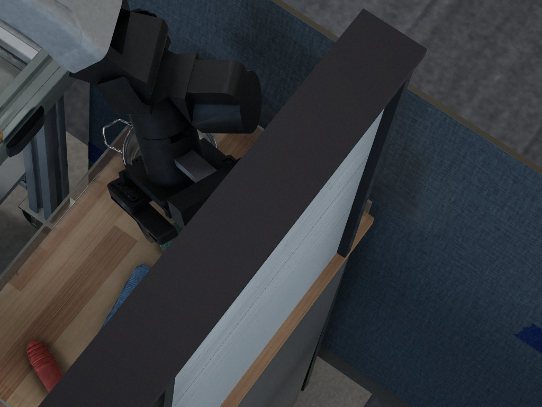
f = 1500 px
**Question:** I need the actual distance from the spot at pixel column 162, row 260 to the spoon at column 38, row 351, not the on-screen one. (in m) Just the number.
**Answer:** 0.41

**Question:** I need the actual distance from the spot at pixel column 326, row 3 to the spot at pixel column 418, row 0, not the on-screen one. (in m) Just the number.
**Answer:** 0.14

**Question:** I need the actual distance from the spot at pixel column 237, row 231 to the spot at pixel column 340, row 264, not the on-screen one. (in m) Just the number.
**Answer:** 0.45

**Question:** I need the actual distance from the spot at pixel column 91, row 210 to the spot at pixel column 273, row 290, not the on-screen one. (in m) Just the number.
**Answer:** 0.30

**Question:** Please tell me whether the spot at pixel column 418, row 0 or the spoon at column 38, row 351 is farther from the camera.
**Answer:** spot at pixel column 418, row 0

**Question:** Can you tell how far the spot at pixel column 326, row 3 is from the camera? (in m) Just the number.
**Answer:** 2.30

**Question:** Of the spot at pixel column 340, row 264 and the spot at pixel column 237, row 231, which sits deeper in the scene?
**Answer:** spot at pixel column 340, row 264

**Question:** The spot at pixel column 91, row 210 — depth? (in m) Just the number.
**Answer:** 1.56

